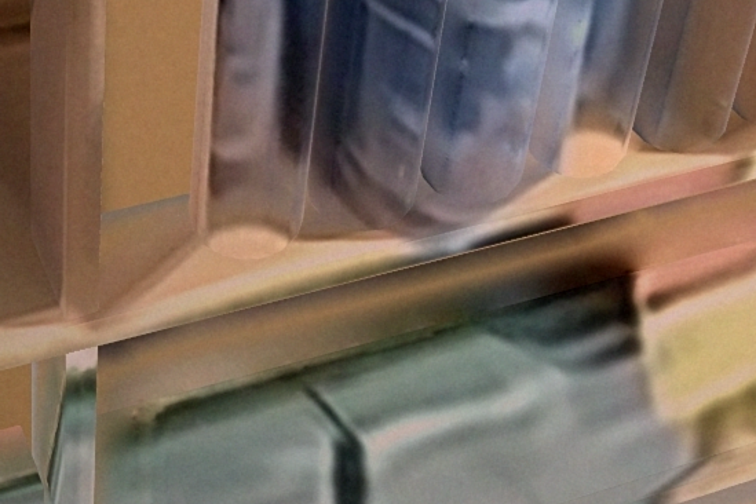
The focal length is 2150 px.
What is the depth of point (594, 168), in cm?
126.9
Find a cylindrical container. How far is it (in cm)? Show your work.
Position in the image: (234, 116)
Edges: (198, 66), (319, 74)
Apparent size = √((319 - 198)² + (74 - 66)²) = 121 px
Physical size ≈ 6.3 cm
Depth = focal length · physical size / apparent size = 2150 · 6.3 / 121 = 111.9 cm
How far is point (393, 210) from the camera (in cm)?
121.1
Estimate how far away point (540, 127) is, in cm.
126.3
